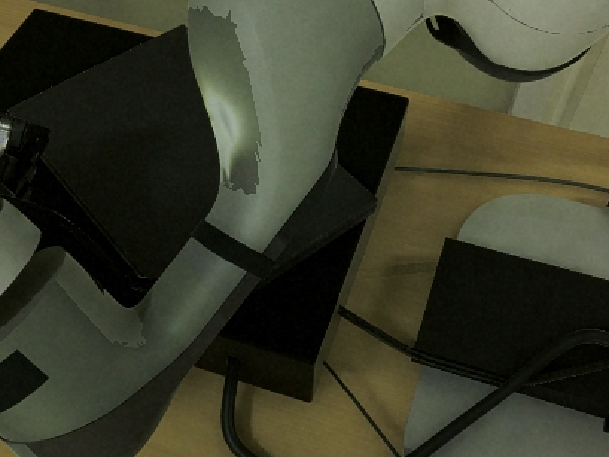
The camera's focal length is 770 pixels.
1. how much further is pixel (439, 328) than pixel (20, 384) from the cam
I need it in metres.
0.378
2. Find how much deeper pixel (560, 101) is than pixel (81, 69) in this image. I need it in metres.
0.859
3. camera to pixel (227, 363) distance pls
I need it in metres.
0.720
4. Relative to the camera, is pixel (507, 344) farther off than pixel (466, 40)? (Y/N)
Y.
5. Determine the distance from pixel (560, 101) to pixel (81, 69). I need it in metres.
1.202
